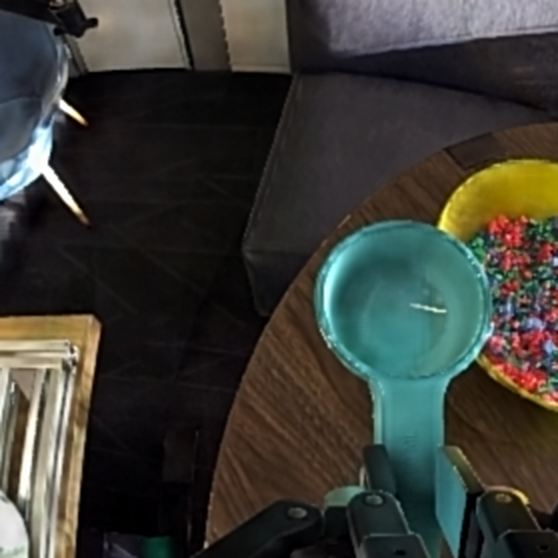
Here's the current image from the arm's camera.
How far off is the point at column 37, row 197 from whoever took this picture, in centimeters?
180 centimetres
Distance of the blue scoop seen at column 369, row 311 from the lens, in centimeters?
21 centimetres
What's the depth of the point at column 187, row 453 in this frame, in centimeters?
122 centimetres
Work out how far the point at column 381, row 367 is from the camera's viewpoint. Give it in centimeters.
20 centimetres
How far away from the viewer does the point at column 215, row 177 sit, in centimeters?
175 centimetres
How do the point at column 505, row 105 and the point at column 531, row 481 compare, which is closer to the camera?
the point at column 531, row 481
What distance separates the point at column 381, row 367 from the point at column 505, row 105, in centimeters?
142 centimetres
